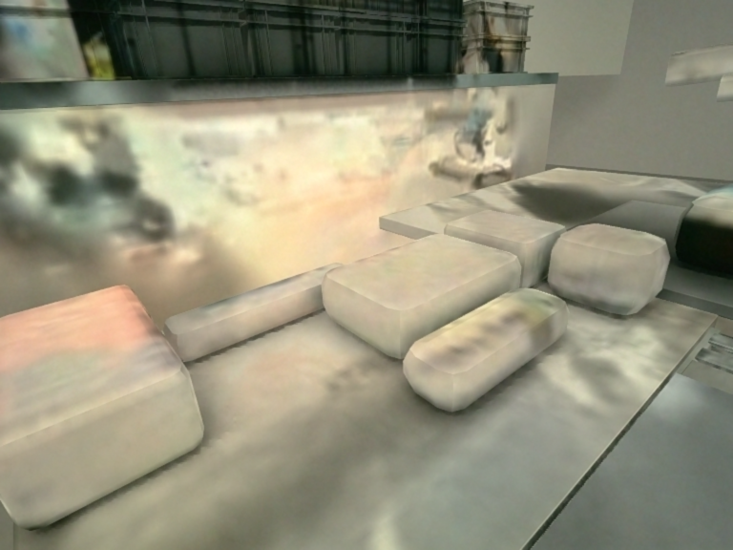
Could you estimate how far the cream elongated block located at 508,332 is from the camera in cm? Approx. 15.9 cm.
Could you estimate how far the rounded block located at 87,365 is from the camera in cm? Approx. 13.1 cm.
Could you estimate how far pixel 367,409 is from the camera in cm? Approx. 15.4 cm.
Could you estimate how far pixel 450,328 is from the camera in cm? Approx. 16.2 cm.
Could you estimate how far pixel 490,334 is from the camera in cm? Approx. 15.7 cm.
